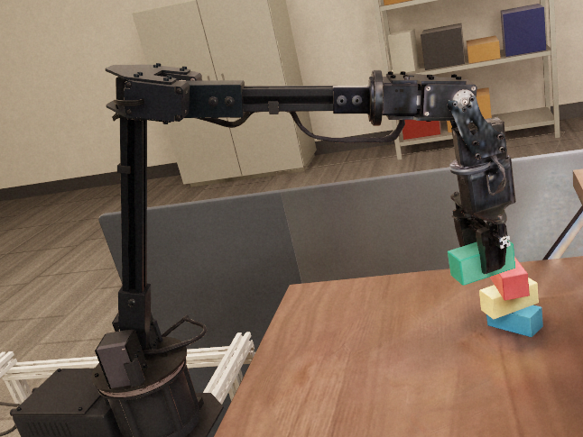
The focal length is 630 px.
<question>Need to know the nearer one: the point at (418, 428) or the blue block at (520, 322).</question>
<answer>the point at (418, 428)</answer>
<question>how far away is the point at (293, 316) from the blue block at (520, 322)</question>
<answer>314mm</answer>
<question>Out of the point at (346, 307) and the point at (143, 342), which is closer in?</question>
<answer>the point at (143, 342)</answer>
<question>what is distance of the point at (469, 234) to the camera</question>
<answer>631mm</answer>
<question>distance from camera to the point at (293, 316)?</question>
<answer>873mm</answer>
